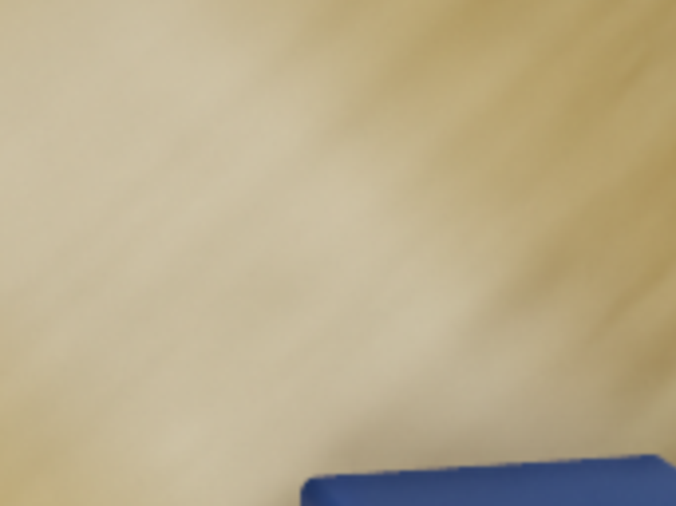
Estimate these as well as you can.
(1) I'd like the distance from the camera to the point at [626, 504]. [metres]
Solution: I'd estimate 0.185 metres.
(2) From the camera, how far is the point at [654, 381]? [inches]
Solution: The depth is 7.9 inches.
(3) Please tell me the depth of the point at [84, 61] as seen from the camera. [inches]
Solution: I'd say 7.4 inches.
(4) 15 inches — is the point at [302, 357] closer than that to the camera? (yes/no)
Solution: yes
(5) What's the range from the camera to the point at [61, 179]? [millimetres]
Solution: Looks like 189 millimetres.
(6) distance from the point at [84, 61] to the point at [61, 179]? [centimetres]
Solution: Roughly 0.9 centimetres in a straight line.
